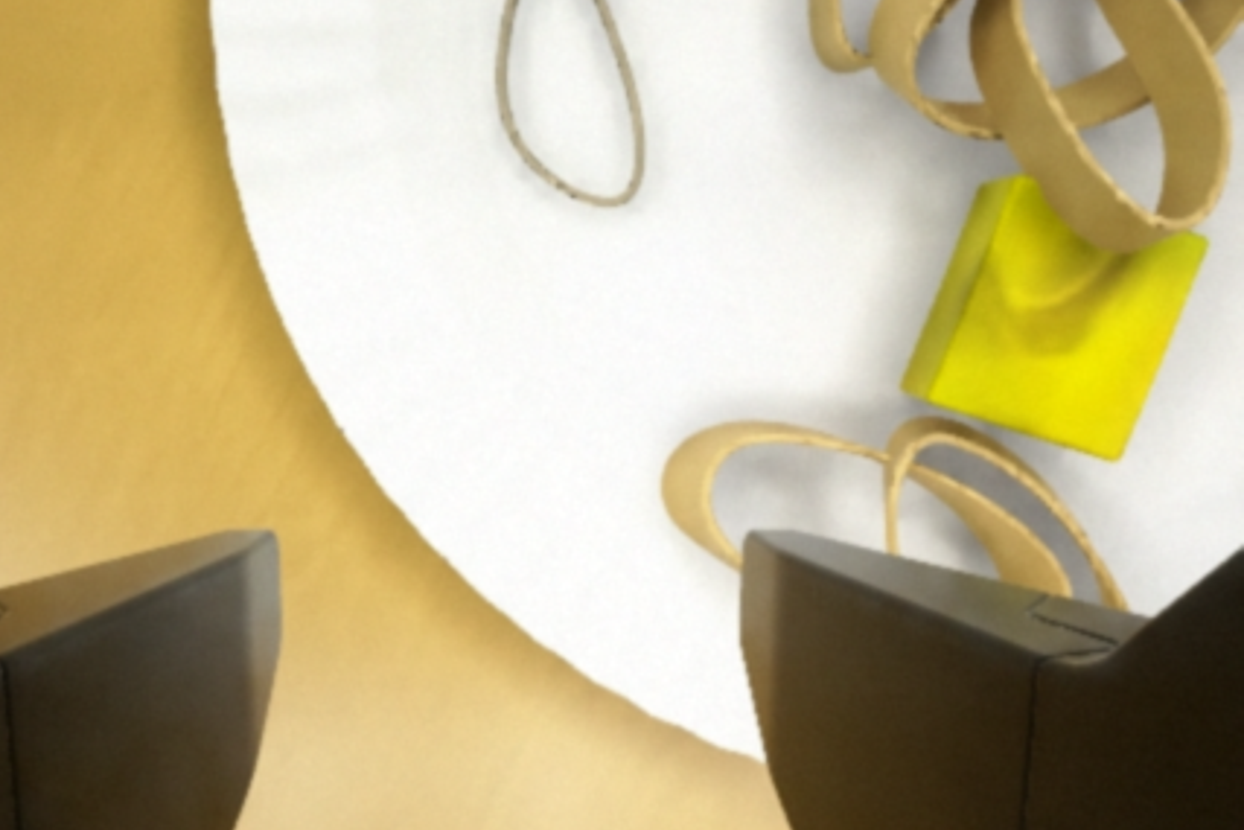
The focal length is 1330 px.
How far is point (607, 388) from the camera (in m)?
0.195
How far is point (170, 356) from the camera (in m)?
0.201
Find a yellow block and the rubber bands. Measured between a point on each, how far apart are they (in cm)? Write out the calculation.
Yellow block: at (1064, 321), depth ≈ 17.6 cm
Rubber bands: at (959, 432), depth ≈ 18.6 cm
Offset across the image ≈ 1.8 cm
Depth offset = 18.6 - 17.6 = 1.0 cm
Distance = √(offset across the image² + depth offset²) = √(1.8² + 1.0²) = 2.1 cm
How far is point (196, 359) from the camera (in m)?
0.201
